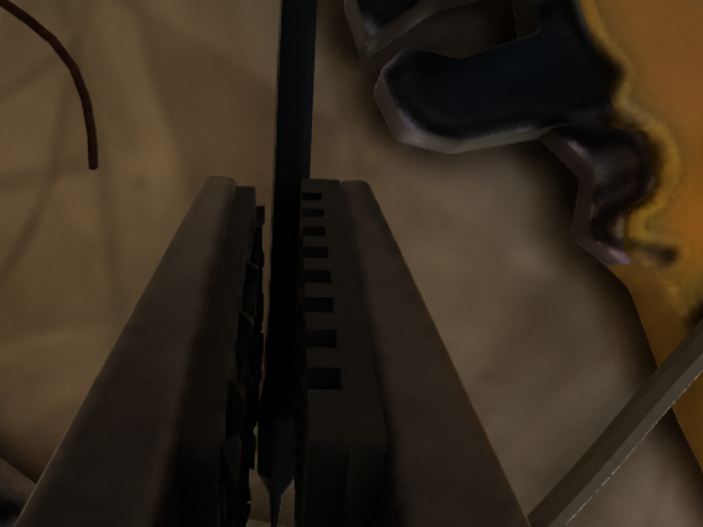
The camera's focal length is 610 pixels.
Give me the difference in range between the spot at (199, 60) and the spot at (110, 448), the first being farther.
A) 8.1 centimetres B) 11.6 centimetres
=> A
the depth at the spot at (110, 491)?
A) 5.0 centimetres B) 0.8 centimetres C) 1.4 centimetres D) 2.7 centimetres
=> D
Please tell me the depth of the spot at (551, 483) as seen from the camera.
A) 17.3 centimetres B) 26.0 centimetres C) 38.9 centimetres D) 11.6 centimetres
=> D
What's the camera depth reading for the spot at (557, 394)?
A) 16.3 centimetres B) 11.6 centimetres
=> B
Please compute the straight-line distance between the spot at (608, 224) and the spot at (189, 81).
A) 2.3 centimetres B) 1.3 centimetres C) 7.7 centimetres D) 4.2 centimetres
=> C
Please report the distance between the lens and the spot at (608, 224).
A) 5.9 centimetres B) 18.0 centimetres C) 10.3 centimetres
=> C
